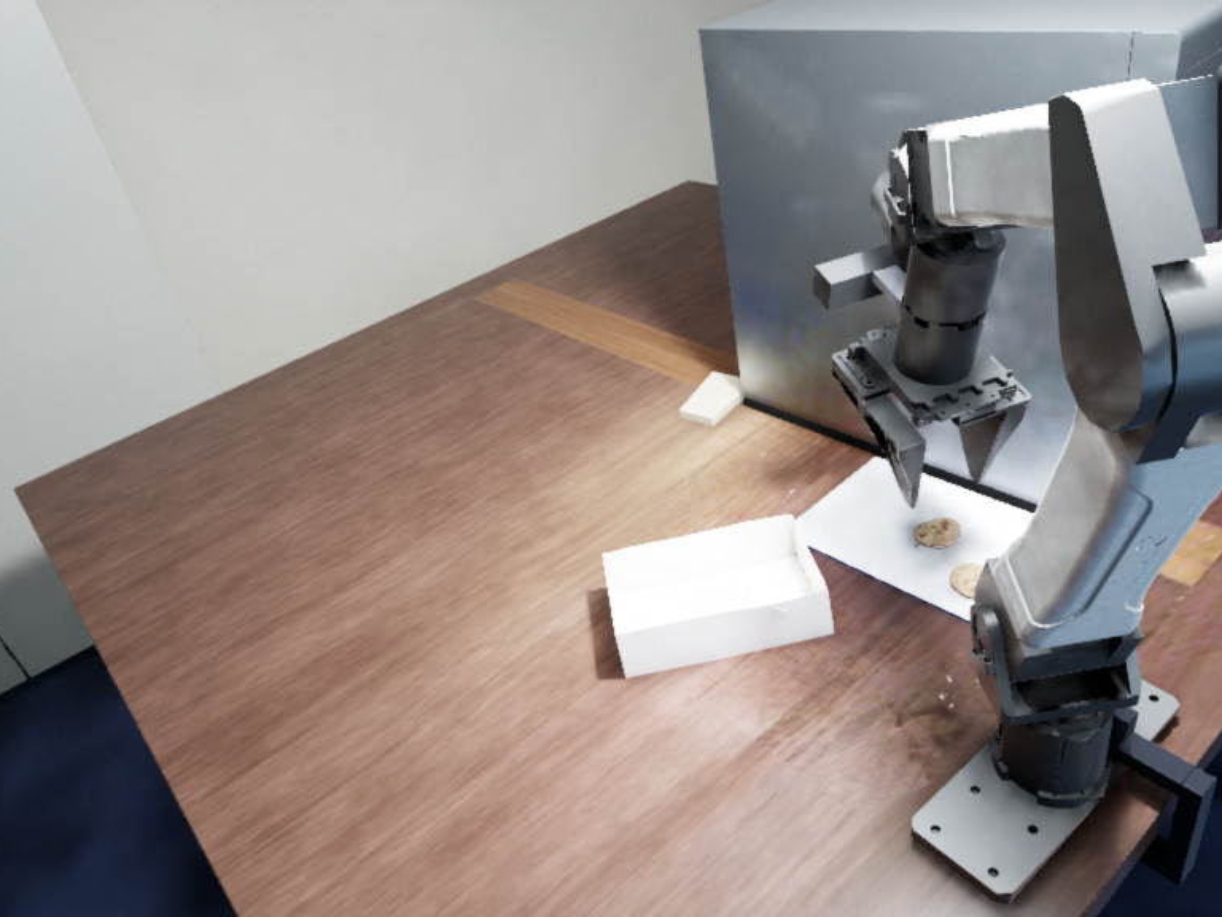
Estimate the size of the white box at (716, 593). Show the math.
Actual span ≈ 17.9 cm
Opposite edges: (612, 616), (819, 571)
Span in the image = √((819 - 612)² + (616 - 571)²) = 212 px
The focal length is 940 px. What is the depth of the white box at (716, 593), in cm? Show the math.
Depth = focal length · actual span / span in the image = 940 · 17.9 / 212 = 79.4 cm
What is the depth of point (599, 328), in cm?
128.7
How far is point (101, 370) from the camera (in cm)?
186.7
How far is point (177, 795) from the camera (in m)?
0.724
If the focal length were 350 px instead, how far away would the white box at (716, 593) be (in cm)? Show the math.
Depth = focal length · actual span / span in the image = 350 · 17.9 / 212 = 29.6 cm
